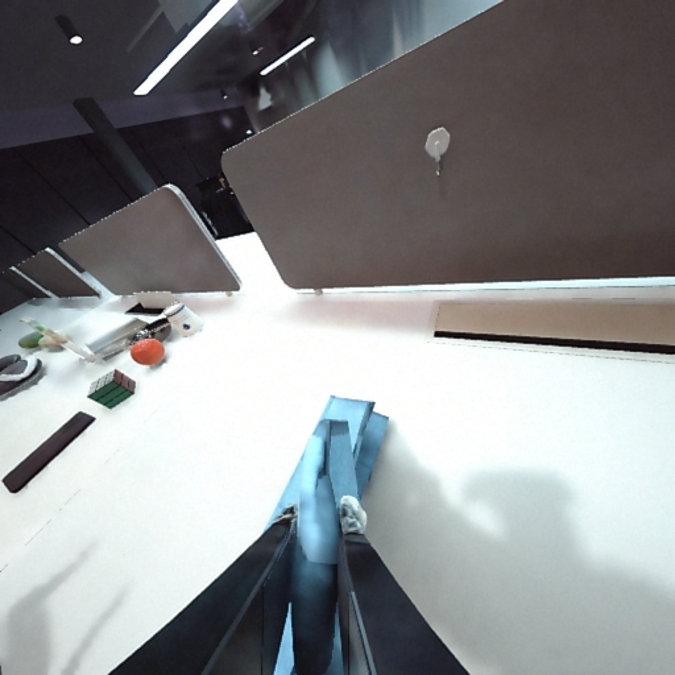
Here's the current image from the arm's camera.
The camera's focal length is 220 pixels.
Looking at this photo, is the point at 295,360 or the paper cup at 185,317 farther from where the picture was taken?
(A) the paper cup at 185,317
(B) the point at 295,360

A

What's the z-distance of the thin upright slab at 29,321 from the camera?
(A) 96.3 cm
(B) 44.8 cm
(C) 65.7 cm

C

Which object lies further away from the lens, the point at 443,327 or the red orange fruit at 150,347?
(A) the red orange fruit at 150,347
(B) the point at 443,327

A

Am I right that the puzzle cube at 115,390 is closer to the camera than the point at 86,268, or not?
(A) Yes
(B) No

A

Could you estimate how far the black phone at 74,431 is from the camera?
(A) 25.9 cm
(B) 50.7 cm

B

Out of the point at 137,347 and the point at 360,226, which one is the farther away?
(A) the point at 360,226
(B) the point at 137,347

B

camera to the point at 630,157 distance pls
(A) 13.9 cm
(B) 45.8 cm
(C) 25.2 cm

C

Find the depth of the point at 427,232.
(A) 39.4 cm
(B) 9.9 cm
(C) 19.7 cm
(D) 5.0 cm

A

